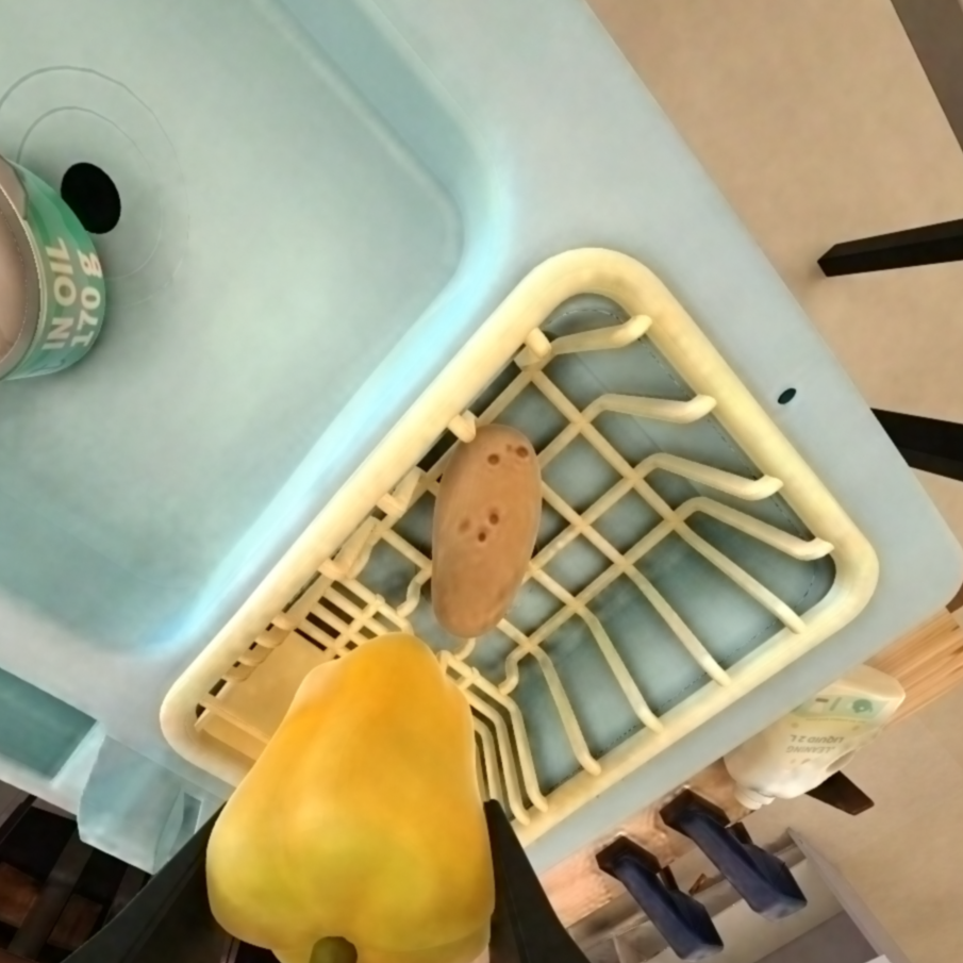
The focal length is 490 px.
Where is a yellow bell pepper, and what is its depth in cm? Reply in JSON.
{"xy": [366, 847], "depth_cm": 7.3}
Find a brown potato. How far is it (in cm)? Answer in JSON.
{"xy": [498, 510], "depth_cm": 14.5}
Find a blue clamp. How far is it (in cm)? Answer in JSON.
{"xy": [648, 891], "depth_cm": 28.5}
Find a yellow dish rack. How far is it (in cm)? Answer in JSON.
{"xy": [616, 278], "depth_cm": 10.3}
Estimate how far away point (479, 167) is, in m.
0.11
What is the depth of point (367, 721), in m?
0.09
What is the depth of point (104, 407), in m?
0.17
